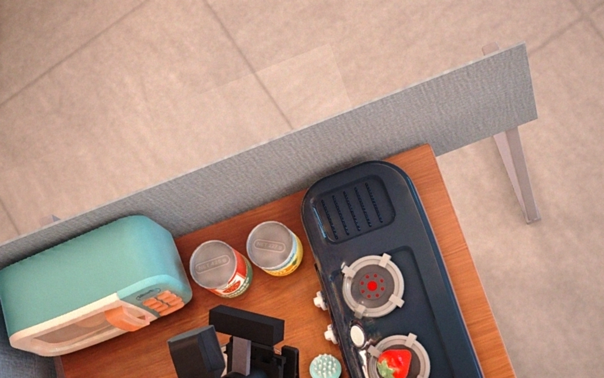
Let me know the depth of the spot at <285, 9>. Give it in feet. 8.4 ft
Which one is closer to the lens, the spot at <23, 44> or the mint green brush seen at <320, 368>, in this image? The mint green brush seen at <320, 368>
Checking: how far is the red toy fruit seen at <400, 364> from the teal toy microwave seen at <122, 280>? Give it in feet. 1.2 ft
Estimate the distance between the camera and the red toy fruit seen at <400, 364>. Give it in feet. 4.9 ft
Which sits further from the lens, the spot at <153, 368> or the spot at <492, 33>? The spot at <492, 33>
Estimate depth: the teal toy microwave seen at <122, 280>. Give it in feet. 5.1 ft
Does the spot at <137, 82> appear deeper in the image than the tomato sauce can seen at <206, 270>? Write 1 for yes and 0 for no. 1
